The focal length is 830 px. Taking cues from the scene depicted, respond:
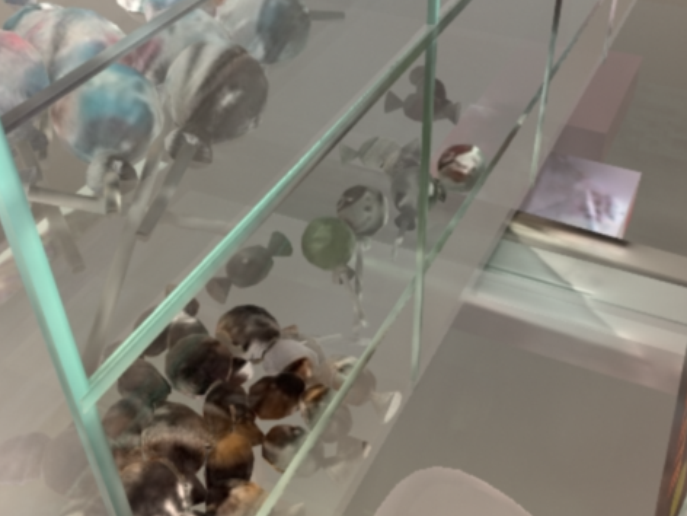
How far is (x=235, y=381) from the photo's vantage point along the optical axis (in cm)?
31.8

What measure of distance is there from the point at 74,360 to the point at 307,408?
0.182m

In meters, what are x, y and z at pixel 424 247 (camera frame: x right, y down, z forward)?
(0.028, -0.004, 0.286)

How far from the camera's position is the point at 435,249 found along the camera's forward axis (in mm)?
312

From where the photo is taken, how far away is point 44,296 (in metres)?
0.118

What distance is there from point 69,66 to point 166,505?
144 millimetres

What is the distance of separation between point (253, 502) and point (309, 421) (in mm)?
41

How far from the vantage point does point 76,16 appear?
19.9cm

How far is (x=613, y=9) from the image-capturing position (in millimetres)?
509

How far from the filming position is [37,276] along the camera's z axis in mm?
115

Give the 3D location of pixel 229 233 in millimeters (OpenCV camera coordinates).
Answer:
(-22, -5, 163)

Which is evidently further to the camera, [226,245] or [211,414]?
[211,414]

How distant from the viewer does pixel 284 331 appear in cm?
33.9

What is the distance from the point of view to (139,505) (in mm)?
266

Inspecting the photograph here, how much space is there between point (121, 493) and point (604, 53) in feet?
1.520

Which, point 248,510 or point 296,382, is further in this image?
point 296,382

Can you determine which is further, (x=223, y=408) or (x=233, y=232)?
(x=223, y=408)

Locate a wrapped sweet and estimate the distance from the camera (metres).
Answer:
(205, 366), 0.312 metres
